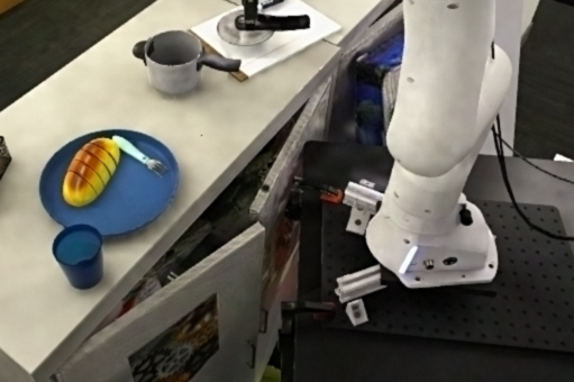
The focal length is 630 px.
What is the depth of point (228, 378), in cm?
147.5
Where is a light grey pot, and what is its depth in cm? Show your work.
Pixel: (169, 55)
Edges: (175, 30), (199, 85)
Span in the image = sqrt((199 - 175)^2 + (85 - 30)^2) = 60 px
True span: about 12.8 cm
Distance from the camera = focal length * true span / span in the image = 630 * 12.8 / 60 = 134.4 cm
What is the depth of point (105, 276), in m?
1.014
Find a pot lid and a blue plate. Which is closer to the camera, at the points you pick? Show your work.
Pot lid: at (269, 24), depth: about 139.0 cm
Blue plate: at (133, 188), depth: about 113.9 cm
Depths: 113.9 < 139.0
Closer: blue plate
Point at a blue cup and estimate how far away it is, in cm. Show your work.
Pixel: (87, 240)
Edges: (68, 227), (96, 284)
Span in the image = sqrt((96 - 68)^2 + (284 - 227)^2) = 64 px
True span: about 10.1 cm
Distance from the camera = focal length * true span / span in the image = 630 * 10.1 / 64 = 99.4 cm
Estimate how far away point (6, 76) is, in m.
2.992
